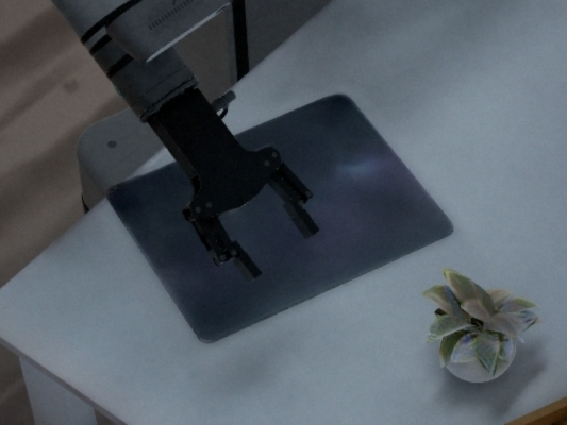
Input: Distance from camera: which is greater, the small potted plant at (492,321) or pixel (346,123)?
Output: pixel (346,123)
Input: Out of pixel (144,15) and pixel (317,171), which one is the farther away?
Output: pixel (317,171)
Input: which is nearer, pixel (129,169) or pixel (321,278)
Output: pixel (321,278)
Input: How far back from the lens is pixel (249,138)? Roughly is fine.
Output: ~1.8 meters
Input: how far away is pixel (212,119) from the camera in this shot
Roughly is fine.
Output: ~1.5 meters
Input: what's the real distance pixel (317,171) to the small potted plant at (492,321)
Roughly is fine.
Output: ~0.3 meters
